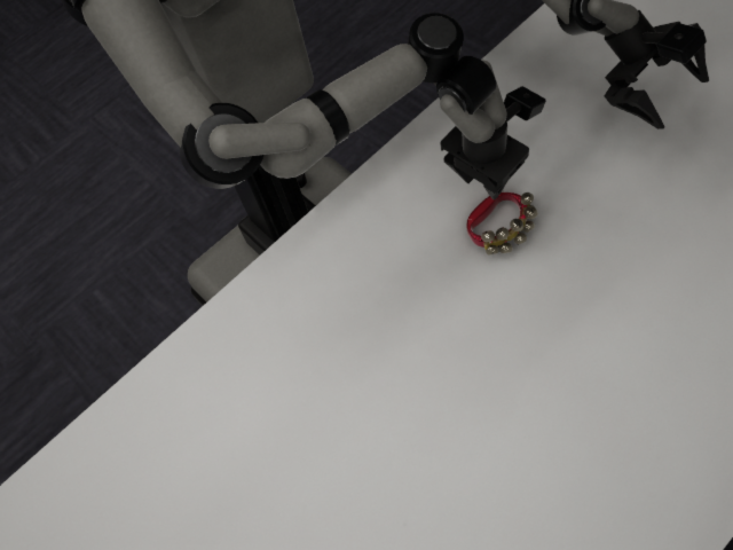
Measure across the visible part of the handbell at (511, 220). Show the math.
Actual span: about 10.4 cm
Edge pixels: (467, 232), (538, 214)
Span in the image = sqrt((538 - 467)^2 + (232 - 214)^2) = 73 px
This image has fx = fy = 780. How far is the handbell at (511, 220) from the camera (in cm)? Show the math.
Depth = focal length * actual span / span in the image = 780 * 10.4 / 73 = 111.1 cm
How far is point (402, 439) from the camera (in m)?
1.028
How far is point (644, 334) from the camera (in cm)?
105.5
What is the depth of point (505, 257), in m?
1.136
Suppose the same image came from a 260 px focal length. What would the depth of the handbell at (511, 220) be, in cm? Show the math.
Depth = focal length * actual span / span in the image = 260 * 10.4 / 73 = 37.0 cm
